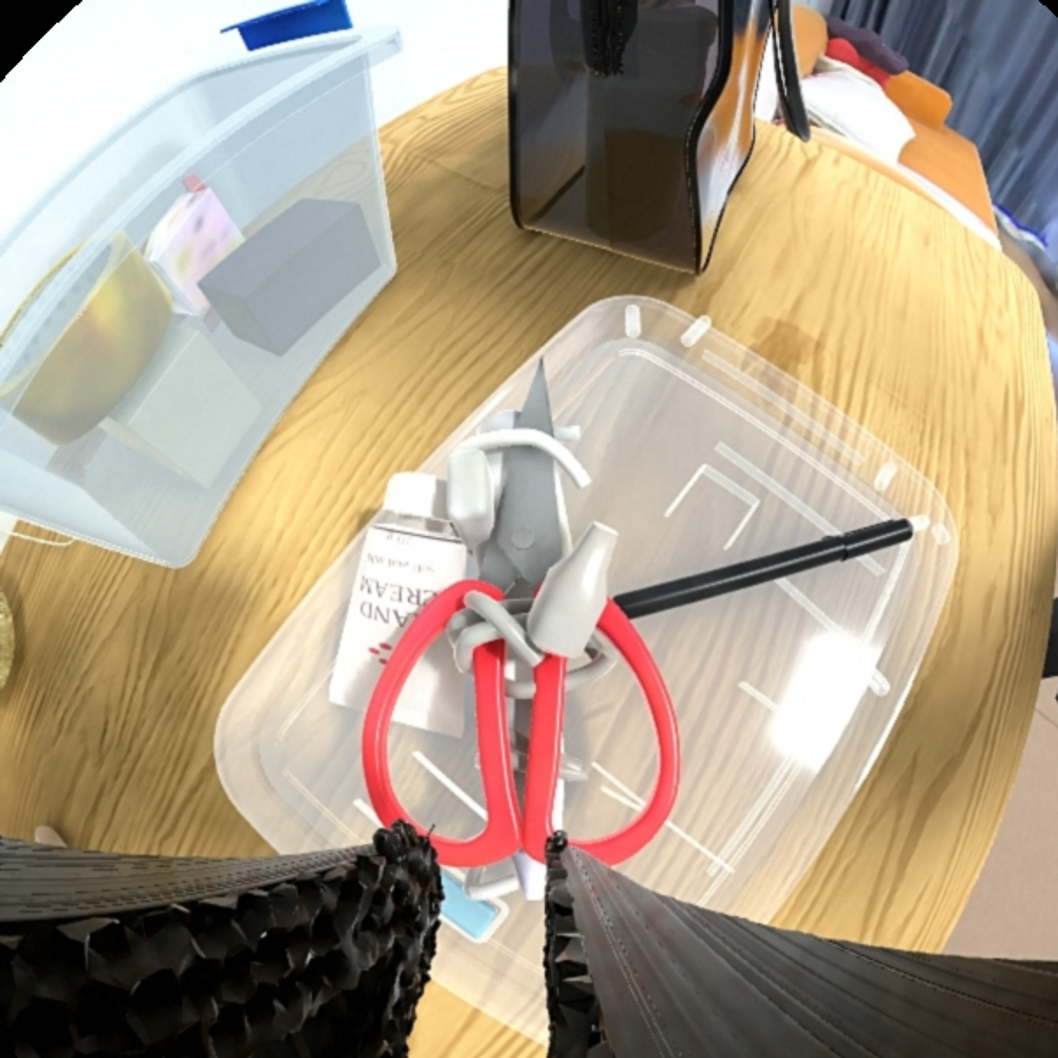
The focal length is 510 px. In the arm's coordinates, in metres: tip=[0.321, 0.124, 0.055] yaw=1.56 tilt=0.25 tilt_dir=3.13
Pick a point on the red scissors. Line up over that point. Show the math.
Red scissors: at (519, 524)
Going straight down, the gripper lands at: (525, 798)
Gap right in the image ≈ -0.002 m
Gap up in the image ≈ 0.083 m
Image right, in the arm's axes = (cos(yaw), sin(yaw)) = (cos(1.56), sin(1.56)) = (0.011, 1.000)
Image up, in the arm's axes = (-sin(yaw), cos(yaw)) = (-1.000, 0.011)
Move = gap right × image right + gap up × image up = -0.002 × (0.011, 1.000) + 0.083 × (-1.000, 0.011) = (-0.083, -0.001) m
Goal = tip + move = (0.321, 0.124) + (-0.083, -0.001) = (0.238, 0.123) m
Distance to move = √((-0.083)² + (-0.001)²) = 0.083 m
Already lined up (within 0.02 m)? 0.083 ≥ 0.02, so no
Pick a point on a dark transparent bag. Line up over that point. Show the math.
Dark transparent bag: at (643, 162)
Going straight down, the gripper lands at: (525, 798)
Gap right in the image ≈ 0.044 m
Gap up in the image ≈ 0.230 m
Image right, in the arm's axes = (cos(yaw), sin(yaw)) = (cos(1.56), sin(1.56)) = (0.011, 1.000)
Image up, in the arm's axes = (-sin(yaw), cos(yaw)) = (-1.000, 0.011)
Move = gap right × image right + gap up × image up = 0.044 × (0.011, 1.000) + 0.230 × (-1.000, 0.011) = (-0.230, 0.047) m
Goal = tip + move = (0.321, 0.124) + (-0.230, 0.047) = (0.091, 0.171) m
Distance to move = √((-0.230)² + 0.047²) = 0.235 m
Already lined up (within 0.02 m)? 0.235 ≥ 0.02, so no
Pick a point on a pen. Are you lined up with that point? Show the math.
Pen: at (768, 570)
Going straight down, the gripper lands at: (525, 798)
Gap right in the image ≈ 0.086 m
Gap up in the image ≈ 0.075 m
Image right, in the arm's axes = (cos(yaw), sin(yaw)) = (cos(1.56), sin(1.56)) = (0.011, 1.000)
Image up, in the arm's axes = (-sin(yaw), cos(yaw)) = (-1.000, 0.011)
Move = gap right × image right + gap up × image up = 0.086 × (0.011, 1.000) + 0.075 × (-1.000, 0.011) = (-0.074, 0.087) m
Goal = tip + move = (0.321, 0.124) + (-0.074, 0.087) = (0.247, 0.211) m
Distance to move = √((-0.074)² + 0.087²) = 0.114 m
Lined up (within 0.02 m)? 0.114 ≥ 0.02, so no
